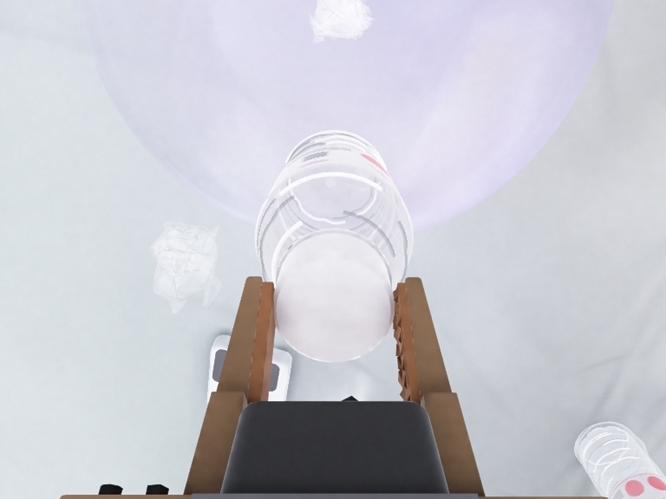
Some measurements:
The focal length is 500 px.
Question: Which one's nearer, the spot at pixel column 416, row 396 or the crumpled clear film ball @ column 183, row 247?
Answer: spot at pixel column 416, row 396

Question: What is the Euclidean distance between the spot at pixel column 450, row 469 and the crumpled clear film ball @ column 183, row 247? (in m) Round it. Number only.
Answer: 0.35

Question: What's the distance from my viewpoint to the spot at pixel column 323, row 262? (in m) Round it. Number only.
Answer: 0.13

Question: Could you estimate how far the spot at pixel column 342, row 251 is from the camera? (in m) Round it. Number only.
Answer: 0.13

